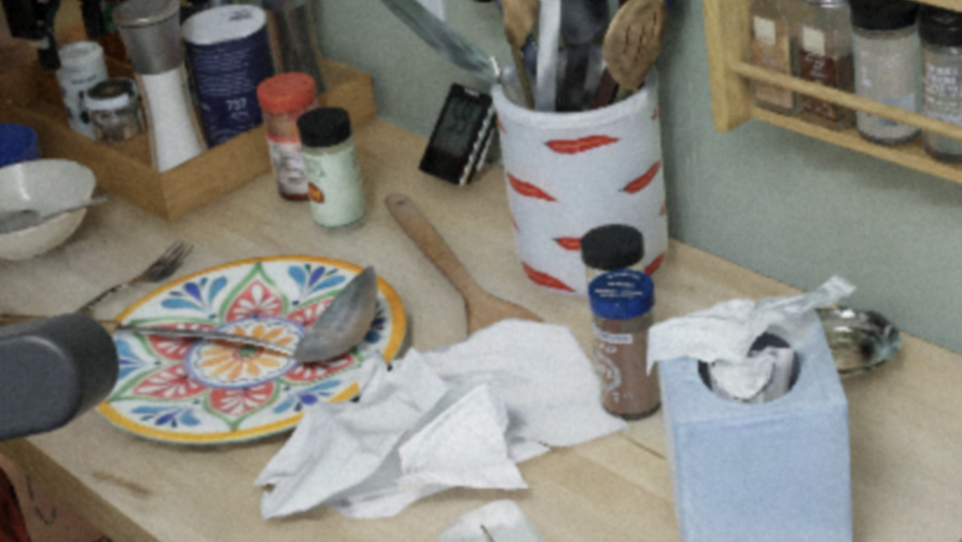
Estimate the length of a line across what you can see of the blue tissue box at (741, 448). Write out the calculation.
True size ≈ 11.8 cm
Opposite edges: (668, 457), (849, 436)
Size in pixels = √((849 - 668)² + (457 - 436)²) = 182 px
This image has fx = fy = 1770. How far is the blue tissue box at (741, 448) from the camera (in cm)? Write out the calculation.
Depth = focal length × true size / size in pixels = 1770 × 11.8 / 182 = 114.8 cm
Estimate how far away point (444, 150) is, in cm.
170.5
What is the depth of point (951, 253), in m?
1.35
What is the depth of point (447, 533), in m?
1.25
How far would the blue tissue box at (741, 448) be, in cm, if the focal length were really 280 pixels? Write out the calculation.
Depth = focal length × true size / size in pixels = 280 × 11.8 / 182 = 18.2 cm
